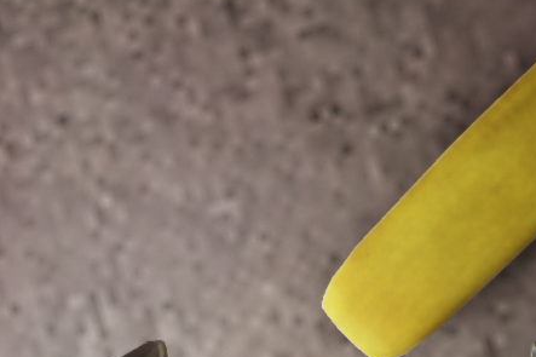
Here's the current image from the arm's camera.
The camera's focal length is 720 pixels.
Would you say the yellow handled chisel seen at 407,295 is less than 0.05 m from the gripper's fingertips? Answer yes or no.
yes

Am I to the right of the spot at pixel 388,171, meaning I should slide left? Answer yes or no.
no

The spot at pixel 388,171: still ahead of the fingertips after they advance 0.05 m in the direction they face? Answer yes or no.
yes

